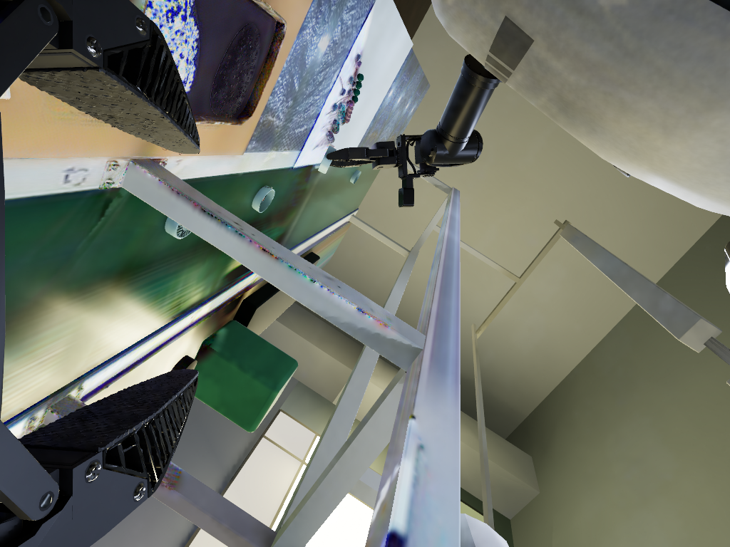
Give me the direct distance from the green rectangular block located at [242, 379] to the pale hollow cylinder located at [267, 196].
0.549 m.
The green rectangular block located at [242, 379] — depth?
1.201 m.
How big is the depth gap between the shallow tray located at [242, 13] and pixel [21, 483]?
0.414 m.
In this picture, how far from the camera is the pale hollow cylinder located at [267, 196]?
1.017 m.
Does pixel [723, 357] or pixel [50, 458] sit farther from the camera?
Pixel [723, 357].
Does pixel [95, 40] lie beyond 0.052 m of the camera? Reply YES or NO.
YES.
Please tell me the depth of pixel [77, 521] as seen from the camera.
0.102 m.
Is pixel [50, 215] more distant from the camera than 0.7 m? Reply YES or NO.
NO.
